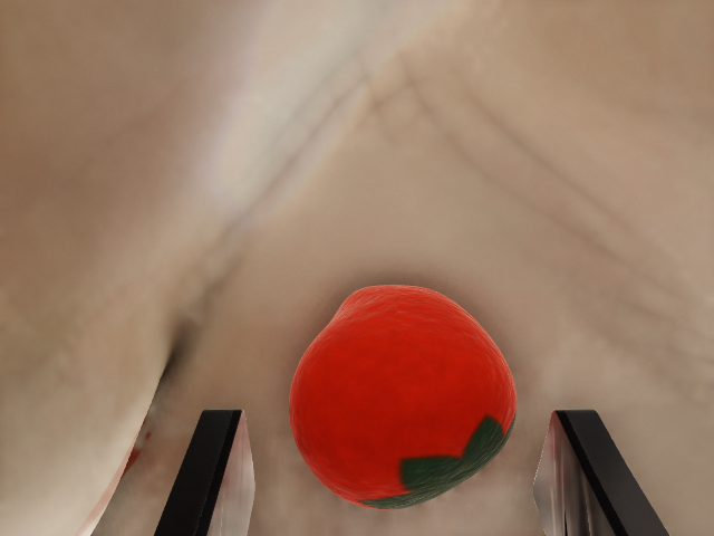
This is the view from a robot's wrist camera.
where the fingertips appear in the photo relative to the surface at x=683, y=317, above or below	below
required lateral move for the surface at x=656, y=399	right
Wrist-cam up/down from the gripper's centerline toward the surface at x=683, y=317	up
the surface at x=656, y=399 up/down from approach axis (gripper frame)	down by 0.011 m
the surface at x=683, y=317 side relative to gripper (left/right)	right
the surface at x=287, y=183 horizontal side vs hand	left
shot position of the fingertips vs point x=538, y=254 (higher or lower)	lower
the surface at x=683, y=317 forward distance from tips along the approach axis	0.023 m
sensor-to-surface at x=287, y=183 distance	0.113 m
